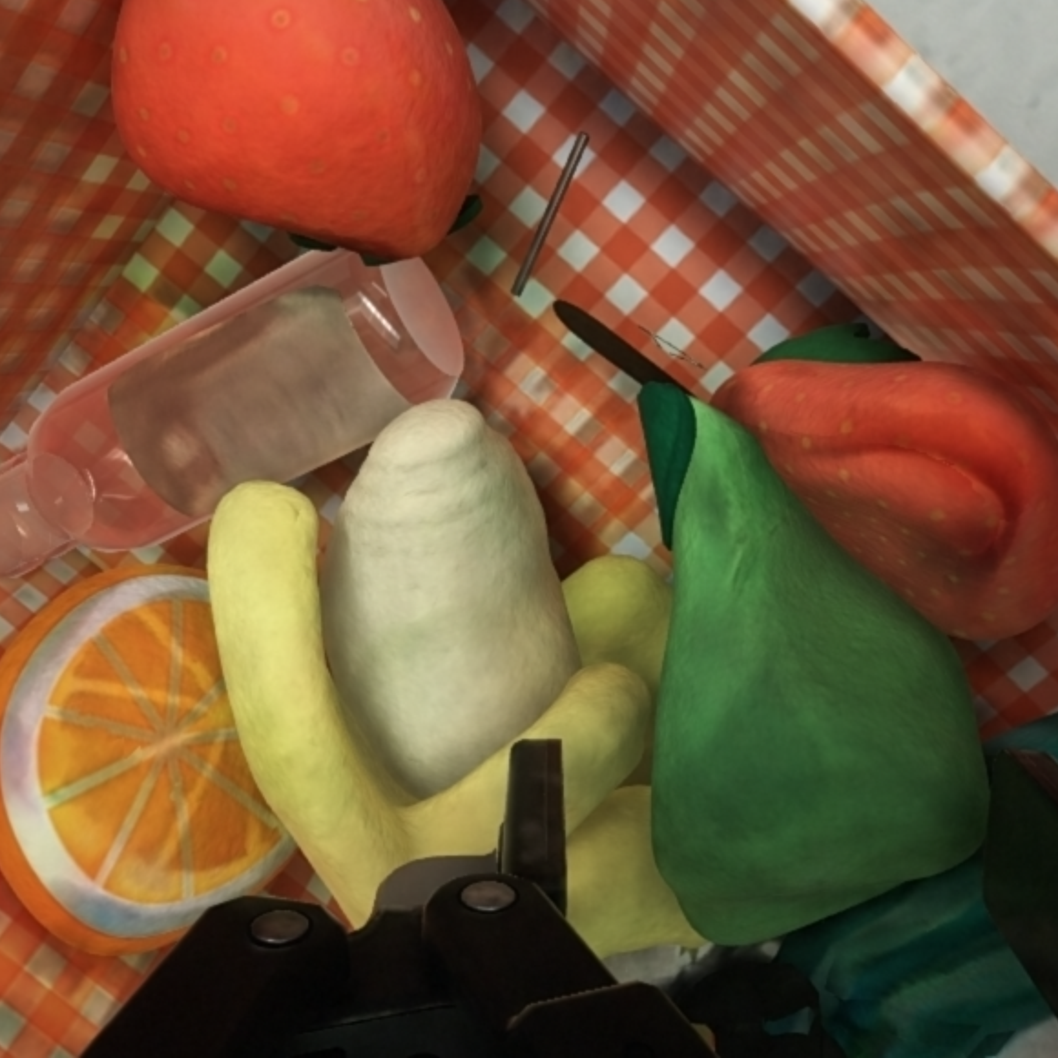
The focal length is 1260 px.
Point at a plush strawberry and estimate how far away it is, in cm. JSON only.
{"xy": [367, 101], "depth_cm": 15.1}
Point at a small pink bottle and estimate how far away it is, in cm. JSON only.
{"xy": [329, 391], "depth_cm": 18.9}
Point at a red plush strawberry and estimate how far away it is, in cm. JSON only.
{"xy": [1004, 498], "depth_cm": 15.0}
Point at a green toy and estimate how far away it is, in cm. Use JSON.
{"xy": [838, 761], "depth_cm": 15.9}
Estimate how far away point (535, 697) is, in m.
0.191
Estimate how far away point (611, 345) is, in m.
0.181
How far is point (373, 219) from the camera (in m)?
0.161
